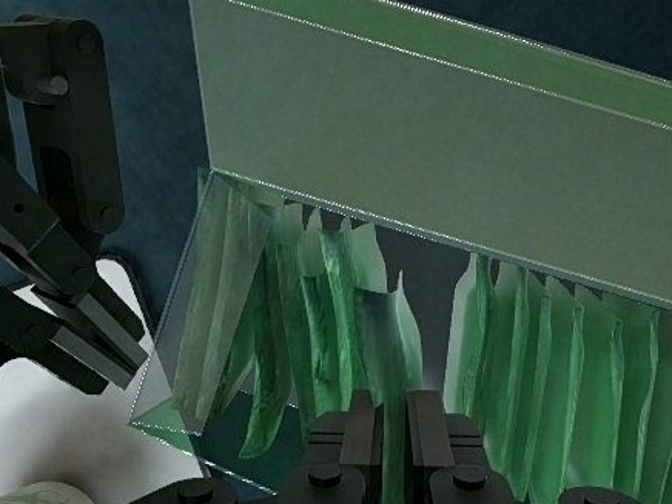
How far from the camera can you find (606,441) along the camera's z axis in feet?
0.869

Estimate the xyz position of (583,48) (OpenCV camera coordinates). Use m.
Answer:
(0.113, -0.093, 0.337)

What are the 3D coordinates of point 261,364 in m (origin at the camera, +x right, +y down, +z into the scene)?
(-0.026, 0.040, 0.264)

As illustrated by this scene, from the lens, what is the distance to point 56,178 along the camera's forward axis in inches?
8.94

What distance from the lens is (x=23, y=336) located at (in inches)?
8.20

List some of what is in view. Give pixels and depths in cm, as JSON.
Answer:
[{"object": "green packet", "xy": [480, 349], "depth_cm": 26.0}]

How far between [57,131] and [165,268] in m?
0.143

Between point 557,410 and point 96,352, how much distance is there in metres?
0.162

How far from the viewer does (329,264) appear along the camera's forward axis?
262 mm

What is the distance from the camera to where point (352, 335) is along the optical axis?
0.267m

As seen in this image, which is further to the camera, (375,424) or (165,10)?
(165,10)

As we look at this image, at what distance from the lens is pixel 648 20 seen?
335 millimetres

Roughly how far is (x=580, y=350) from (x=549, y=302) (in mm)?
21

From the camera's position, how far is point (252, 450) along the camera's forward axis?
0.265 m

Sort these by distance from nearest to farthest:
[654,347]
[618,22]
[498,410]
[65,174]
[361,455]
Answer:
[361,455], [65,174], [654,347], [498,410], [618,22]

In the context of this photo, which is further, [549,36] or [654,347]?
[549,36]

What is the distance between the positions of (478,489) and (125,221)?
0.274m

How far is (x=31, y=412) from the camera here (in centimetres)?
34.9
